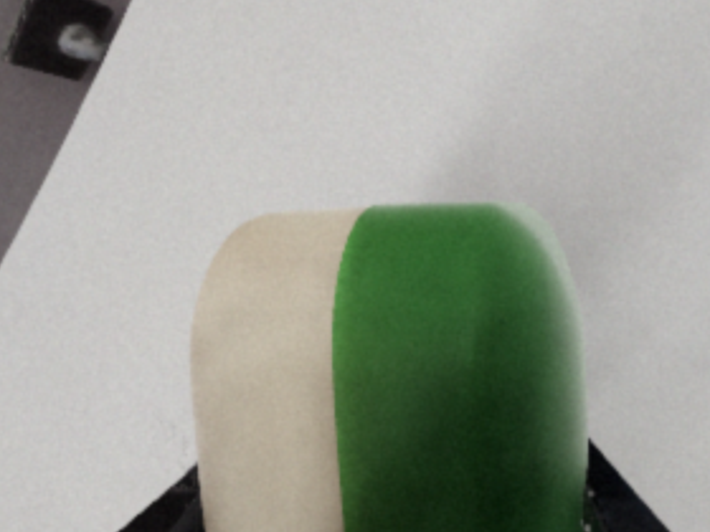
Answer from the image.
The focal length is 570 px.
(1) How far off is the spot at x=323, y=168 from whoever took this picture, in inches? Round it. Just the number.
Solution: 8
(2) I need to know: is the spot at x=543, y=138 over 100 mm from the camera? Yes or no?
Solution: yes
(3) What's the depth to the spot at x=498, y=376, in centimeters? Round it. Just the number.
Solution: 6
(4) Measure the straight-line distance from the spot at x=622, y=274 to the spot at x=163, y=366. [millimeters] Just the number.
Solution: 179
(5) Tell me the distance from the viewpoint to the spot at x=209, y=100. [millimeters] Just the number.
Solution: 221
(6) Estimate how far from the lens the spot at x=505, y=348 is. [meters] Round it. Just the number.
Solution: 0.06
